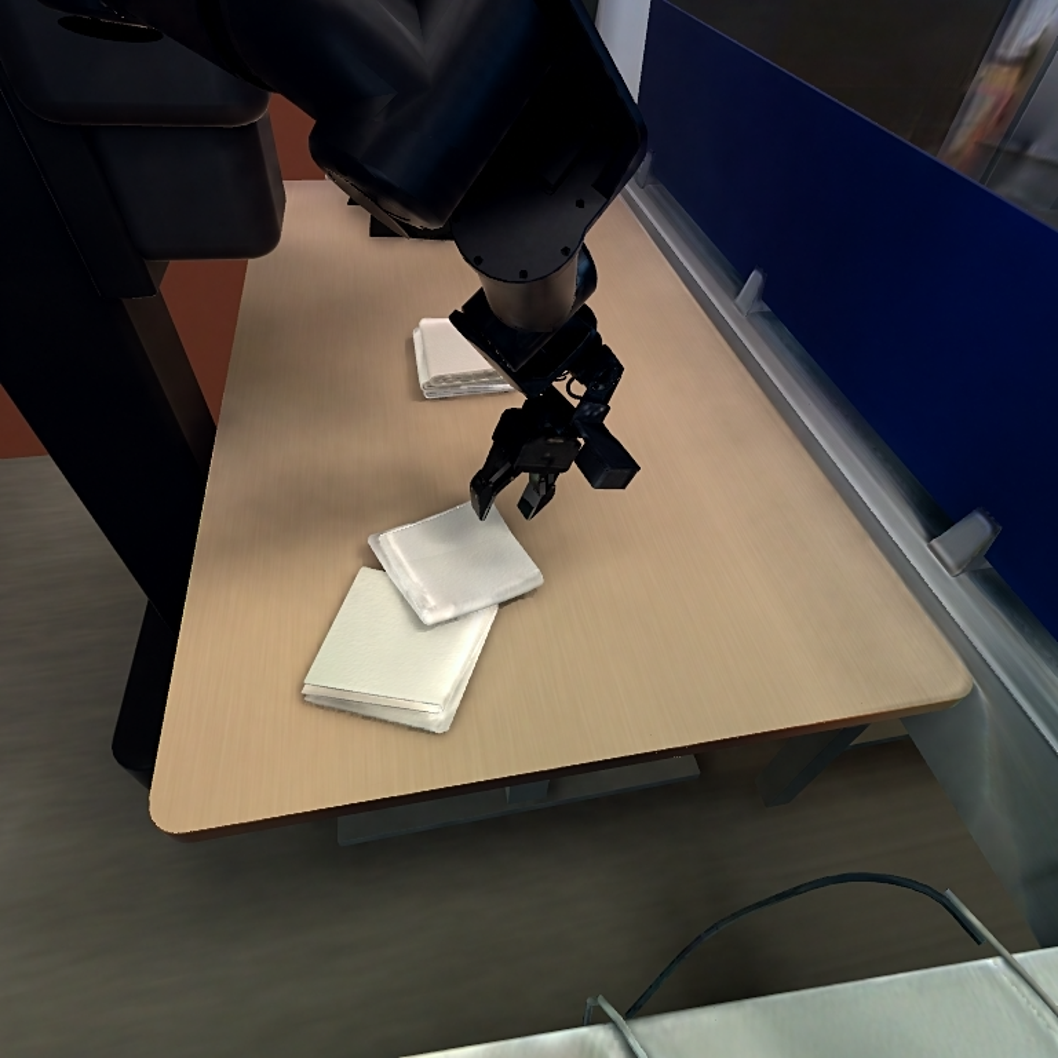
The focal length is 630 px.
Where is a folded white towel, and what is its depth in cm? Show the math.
Pixel: (460, 547)
Edges: (394, 583), (516, 541)
Size in the image = sqrt((516 - 394)^2 + (583 - 541)^2) = 129 px
True size ≈ 15.9 cm
Distance from the camera = focal length * true size / size in the image = 630 * 15.9 / 129 = 77.7 cm
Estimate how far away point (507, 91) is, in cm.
30.6
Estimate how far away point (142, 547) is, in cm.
102.2
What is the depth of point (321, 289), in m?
1.227
